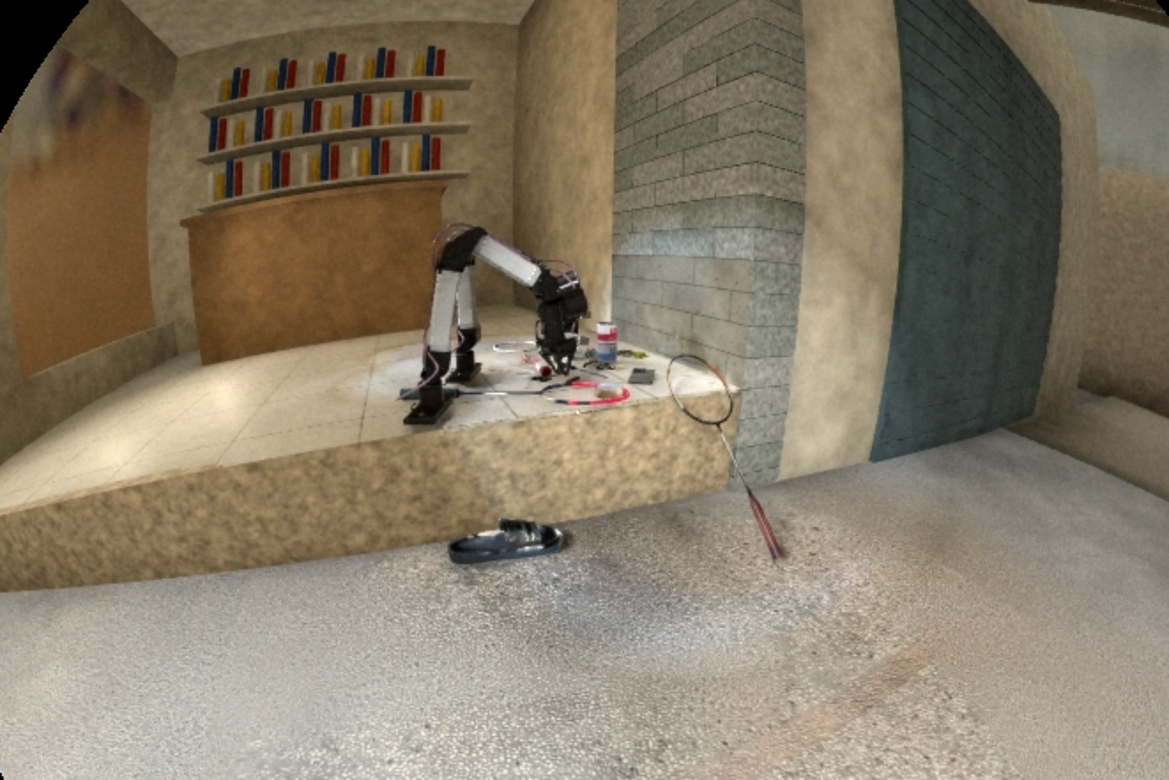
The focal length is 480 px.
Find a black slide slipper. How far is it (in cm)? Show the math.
Pixel: (515, 536)
Opposite edges: (447, 545), (562, 532)
Size in the image = sqrt((562 - 447)^2 + (545 - 532)^2) = 116 px
Physical size ≈ 30.1 cm
Distance from the camera = focal length * physical size / size in the image = 480 * 30.1 / 116 = 124.6 cm
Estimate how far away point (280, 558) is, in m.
1.01
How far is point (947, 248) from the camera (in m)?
1.69
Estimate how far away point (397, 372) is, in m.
1.65
